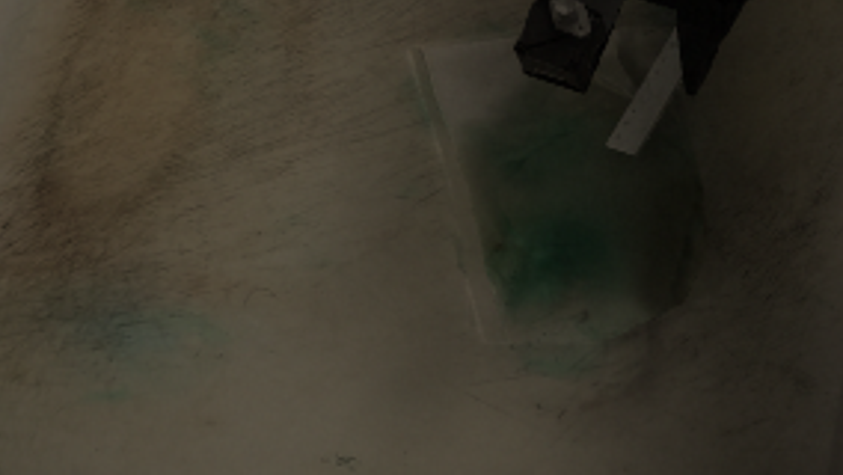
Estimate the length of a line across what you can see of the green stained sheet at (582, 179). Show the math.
Physical size ~ 9.1 cm
Endpoints: (469, 200), (697, 158)
Size in the image = sqrt((697 - 469)**2 + (200 - 158)**2) = 232 px
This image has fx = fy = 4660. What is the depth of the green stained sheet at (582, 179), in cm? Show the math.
Distance from the camera = focal length * physical size / size in the image = 4660 * 9.1 / 232 = 182.8 cm
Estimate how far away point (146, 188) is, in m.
1.797
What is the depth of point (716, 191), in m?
1.804
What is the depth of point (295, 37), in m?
1.856
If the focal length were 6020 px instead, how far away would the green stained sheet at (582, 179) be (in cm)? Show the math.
Distance from the camera = focal length * physical size / size in the image = 6020 * 9.1 / 232 = 236.1 cm
